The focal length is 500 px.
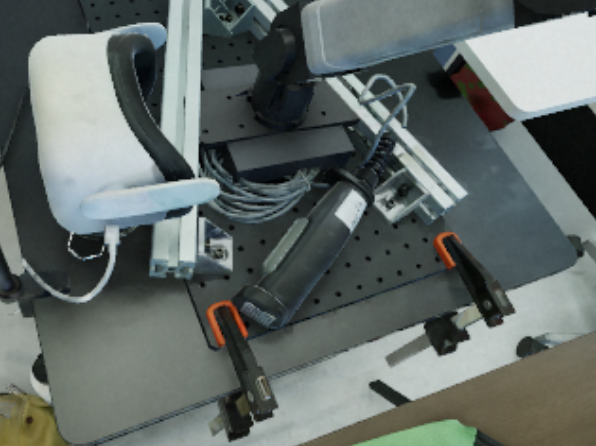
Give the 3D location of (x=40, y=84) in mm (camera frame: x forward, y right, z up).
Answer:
(346, -191, 103)

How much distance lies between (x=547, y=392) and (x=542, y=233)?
0.18 m

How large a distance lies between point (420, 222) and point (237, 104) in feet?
0.80

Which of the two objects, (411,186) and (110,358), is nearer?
(110,358)

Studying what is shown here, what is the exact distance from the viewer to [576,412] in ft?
1.93

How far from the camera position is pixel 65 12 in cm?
59.9

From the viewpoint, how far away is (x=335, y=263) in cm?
52.5

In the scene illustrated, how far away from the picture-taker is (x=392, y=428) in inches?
20.22

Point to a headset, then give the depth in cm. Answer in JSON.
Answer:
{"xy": [87, 169], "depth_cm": 32.8}

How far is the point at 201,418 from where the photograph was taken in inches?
43.54

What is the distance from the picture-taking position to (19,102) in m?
0.51

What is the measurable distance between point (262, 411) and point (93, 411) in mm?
141

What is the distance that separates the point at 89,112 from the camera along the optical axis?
338mm

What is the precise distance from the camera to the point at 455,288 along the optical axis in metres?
0.57

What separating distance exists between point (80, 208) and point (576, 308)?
62.30 inches

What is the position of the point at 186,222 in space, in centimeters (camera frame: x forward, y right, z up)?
(45.1, -10.5, 0.1)

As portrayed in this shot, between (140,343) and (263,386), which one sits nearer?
(263,386)

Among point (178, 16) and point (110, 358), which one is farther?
point (178, 16)
